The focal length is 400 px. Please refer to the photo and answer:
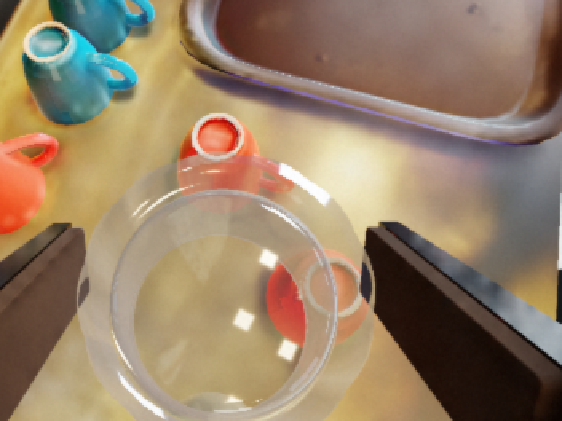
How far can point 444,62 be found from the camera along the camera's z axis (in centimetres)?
35.6

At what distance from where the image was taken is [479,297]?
5.9 centimetres

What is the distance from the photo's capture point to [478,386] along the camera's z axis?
0.174 ft

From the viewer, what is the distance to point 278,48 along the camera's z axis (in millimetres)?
338

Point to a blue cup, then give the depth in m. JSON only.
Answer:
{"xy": [79, 82], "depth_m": 0.264}

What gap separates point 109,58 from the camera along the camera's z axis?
0.27 m

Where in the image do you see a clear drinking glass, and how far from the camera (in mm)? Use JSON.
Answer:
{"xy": [205, 329], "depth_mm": 74}

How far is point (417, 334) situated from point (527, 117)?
0.32 meters

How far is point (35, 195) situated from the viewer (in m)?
0.26

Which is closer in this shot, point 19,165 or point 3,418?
point 3,418

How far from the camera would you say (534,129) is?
32.5 cm

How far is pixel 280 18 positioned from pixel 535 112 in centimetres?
20.4

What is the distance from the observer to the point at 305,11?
35.4 cm

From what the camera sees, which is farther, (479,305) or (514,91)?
(514,91)

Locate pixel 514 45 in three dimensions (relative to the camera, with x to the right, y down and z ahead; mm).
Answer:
(179, -133, 371)

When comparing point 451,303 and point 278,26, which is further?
point 278,26

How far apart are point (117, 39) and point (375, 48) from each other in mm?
213

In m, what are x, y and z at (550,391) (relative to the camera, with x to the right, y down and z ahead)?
(0.024, 0.017, 0.044)

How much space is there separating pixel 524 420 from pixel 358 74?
0.32 m
